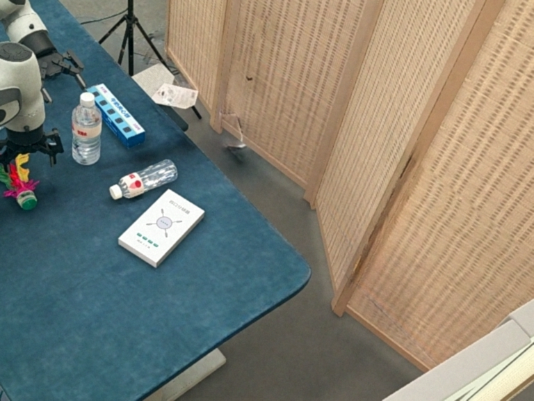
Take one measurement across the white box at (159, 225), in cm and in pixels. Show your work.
Physical size ≈ 11.4 cm
Edges: (145, 212), (178, 243)
Apparent size = √((178 - 145)² + (243 - 212)²) = 45 px
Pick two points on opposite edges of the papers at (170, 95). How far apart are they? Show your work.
Physical size ≈ 14.0 cm
Edges: (156, 92), (196, 101)
Apparent size = √((196 - 156)² + (101 - 92)²) = 41 px
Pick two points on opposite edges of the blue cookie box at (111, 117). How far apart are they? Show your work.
Physical size ≈ 6.6 cm
Edges: (105, 123), (124, 107)
Apparent size = √((124 - 105)² + (123 - 107)²) = 25 px
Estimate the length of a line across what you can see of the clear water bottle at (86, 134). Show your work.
Physical size ≈ 6.5 cm
Edges: (73, 134), (100, 134)
Apparent size = 100 - 73 = 27 px
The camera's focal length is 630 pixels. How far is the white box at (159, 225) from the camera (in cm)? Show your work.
Depth = focal length × physical size / apparent size = 630 × 11.4 / 45 = 159.6 cm
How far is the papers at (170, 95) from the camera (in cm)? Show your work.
Depth = focal length × physical size / apparent size = 630 × 14.0 / 41 = 215.1 cm
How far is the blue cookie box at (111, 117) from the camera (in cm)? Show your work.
Depth = focal length × physical size / apparent size = 630 × 6.6 / 25 = 166.3 cm
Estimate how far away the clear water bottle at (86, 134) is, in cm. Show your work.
Depth = focal length × physical size / apparent size = 630 × 6.5 / 27 = 151.7 cm
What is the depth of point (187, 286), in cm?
144.9
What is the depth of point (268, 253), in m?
1.541
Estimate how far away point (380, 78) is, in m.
1.894
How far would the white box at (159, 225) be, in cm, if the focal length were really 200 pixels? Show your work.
Depth = focal length × physical size / apparent size = 200 × 11.4 / 45 = 50.7 cm
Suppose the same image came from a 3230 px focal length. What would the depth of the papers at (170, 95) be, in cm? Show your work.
Depth = focal length × physical size / apparent size = 3230 × 14.0 / 41 = 1102.9 cm
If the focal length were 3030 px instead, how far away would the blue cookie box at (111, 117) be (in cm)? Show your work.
Depth = focal length × physical size / apparent size = 3030 × 6.6 / 25 = 799.9 cm
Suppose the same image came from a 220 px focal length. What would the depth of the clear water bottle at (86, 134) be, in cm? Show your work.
Depth = focal length × physical size / apparent size = 220 × 6.5 / 27 = 53.0 cm
